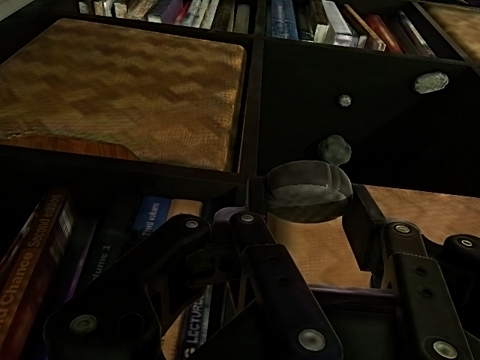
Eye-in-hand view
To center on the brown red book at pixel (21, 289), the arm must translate left.
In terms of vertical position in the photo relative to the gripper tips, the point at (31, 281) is further down.
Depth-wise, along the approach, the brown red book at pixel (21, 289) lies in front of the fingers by 5.4 centimeters.
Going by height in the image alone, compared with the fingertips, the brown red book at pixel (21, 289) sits lower.
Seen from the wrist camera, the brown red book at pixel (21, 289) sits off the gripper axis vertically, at 10.3 centimeters down.
